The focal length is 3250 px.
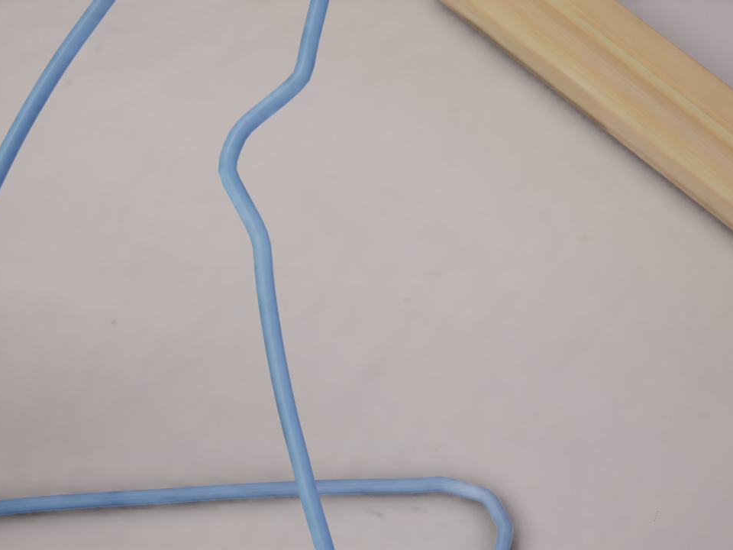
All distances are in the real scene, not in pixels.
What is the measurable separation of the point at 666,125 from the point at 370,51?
102mm

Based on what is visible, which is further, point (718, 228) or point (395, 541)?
point (718, 228)

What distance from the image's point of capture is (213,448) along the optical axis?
901 millimetres

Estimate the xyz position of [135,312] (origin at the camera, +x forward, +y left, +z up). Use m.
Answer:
(0.926, 0.066, -0.011)

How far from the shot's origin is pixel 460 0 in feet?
3.189

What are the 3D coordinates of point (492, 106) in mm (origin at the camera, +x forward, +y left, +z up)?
(965, -37, 50)

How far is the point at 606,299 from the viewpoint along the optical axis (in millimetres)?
927

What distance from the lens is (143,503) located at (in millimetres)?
888

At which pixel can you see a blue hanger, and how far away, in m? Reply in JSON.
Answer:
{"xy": [87, 502], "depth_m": 0.886}

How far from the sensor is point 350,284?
0.931m

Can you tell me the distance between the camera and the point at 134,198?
94.8cm

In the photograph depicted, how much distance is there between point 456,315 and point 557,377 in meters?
0.035

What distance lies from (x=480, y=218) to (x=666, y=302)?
60 mm

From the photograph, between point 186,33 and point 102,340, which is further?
point 186,33

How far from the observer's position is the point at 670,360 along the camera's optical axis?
0.916 m

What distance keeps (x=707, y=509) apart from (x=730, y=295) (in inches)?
2.78

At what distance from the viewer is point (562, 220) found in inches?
37.10

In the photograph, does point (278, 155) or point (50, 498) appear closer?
point (50, 498)
